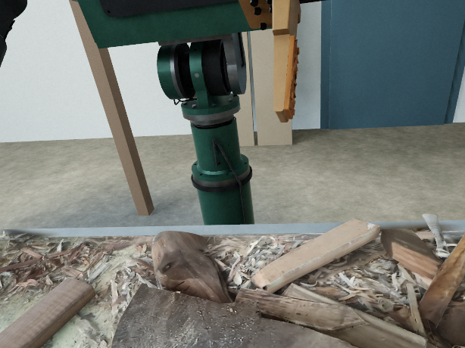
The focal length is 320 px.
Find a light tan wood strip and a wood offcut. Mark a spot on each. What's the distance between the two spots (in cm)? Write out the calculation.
Light tan wood strip: pixel (334, 240), depth ≈ 35.8 cm
Wood offcut: pixel (417, 256), depth ≈ 32.5 cm
Offset in the image plane ≈ 7.6 cm
Depth offset = 35.8 - 32.5 = 3.3 cm
Straight-line distance = √(offset in the image plane² + depth offset²) = √(7.6² + 3.3²) = 8.3 cm
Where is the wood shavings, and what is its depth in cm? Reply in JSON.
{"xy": [32, 261], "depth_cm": 47.2}
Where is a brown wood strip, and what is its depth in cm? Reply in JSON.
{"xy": [44, 313], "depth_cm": 36.9}
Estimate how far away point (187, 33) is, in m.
0.518
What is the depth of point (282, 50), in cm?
13.9
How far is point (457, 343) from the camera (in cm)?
28.6
